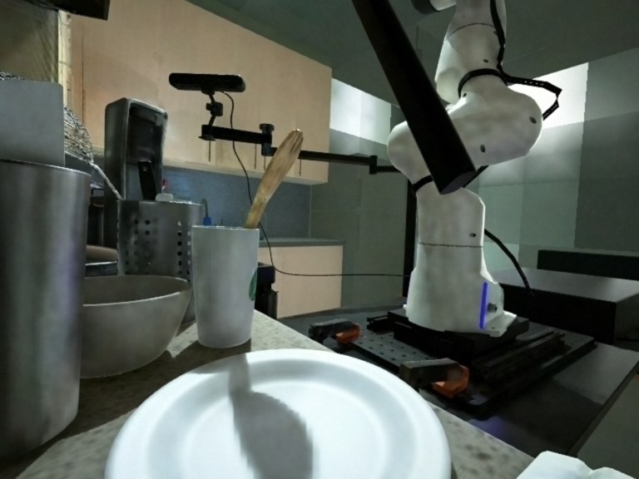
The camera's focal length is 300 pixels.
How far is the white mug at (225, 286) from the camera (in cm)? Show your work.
True size: about 14.9 cm
Endpoints: (225, 227), (225, 347)
Size in the image = 347 - 227 = 120 px
Depth = focal length * true size / size in the image = 300 * 14.9 / 120 = 37.2 cm
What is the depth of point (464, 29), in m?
0.538
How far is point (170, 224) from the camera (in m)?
0.421
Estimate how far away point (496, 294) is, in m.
0.544
